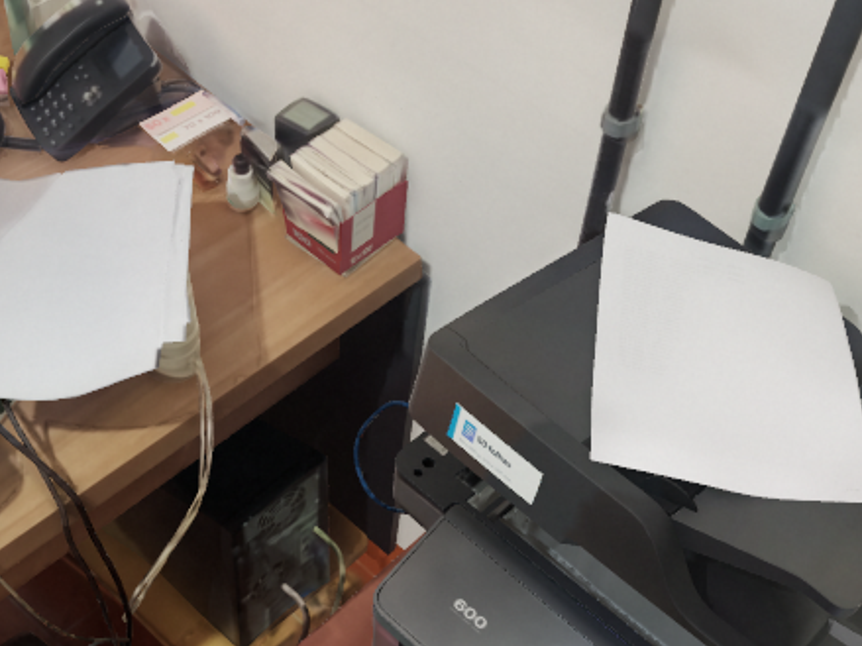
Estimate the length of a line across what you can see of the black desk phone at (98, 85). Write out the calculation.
Actual size ≈ 18.9 cm
Edges: (29, 127), (155, 51)
Apparent size = √((155 - 29)² + (127 - 51)²) = 147 px
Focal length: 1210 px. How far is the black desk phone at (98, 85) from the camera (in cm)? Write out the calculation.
Distance from the camera = focal length × actual size / apparent size = 1210 × 18.9 / 147 = 155.6 cm
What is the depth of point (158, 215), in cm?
133.1
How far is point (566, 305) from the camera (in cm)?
94.4
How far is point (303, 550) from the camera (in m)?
1.952
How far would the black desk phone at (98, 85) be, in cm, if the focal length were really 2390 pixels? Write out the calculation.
Distance from the camera = focal length × actual size / apparent size = 2390 × 18.9 / 147 = 307.3 cm
